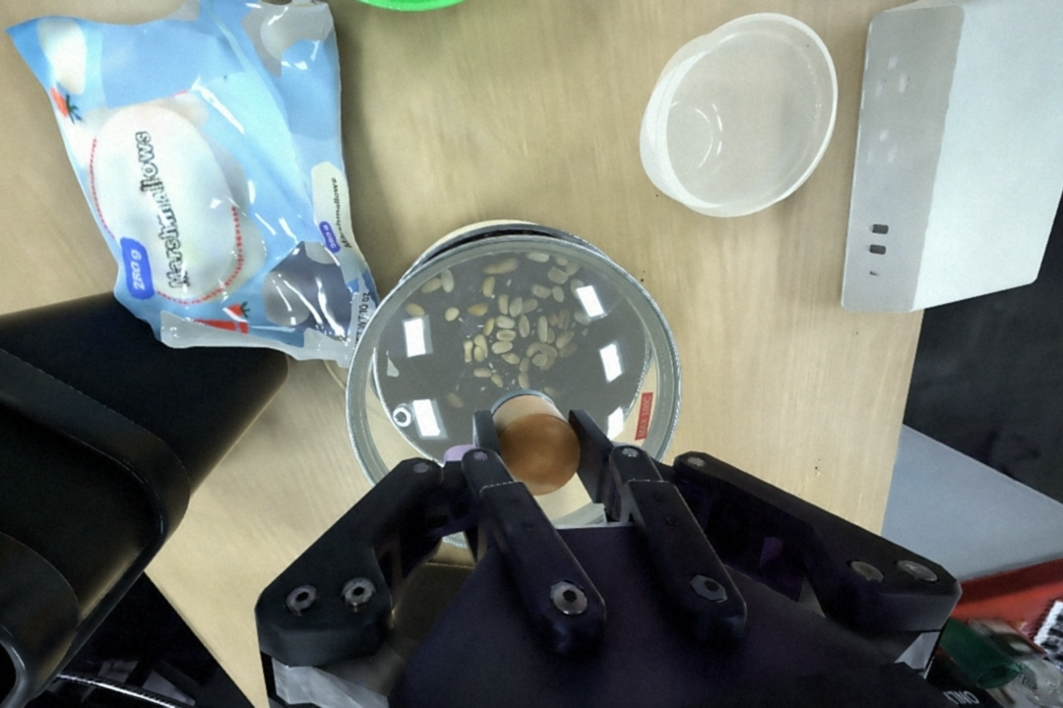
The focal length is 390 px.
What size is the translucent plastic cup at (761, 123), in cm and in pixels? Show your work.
Real span ≈ 9.5 cm
Edges: (661, 73), (823, 154)
Span in pixels = √((823 - 661)² + (154 - 73)²) = 181 px
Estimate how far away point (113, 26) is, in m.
0.187
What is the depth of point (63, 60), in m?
0.191
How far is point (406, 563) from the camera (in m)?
0.108
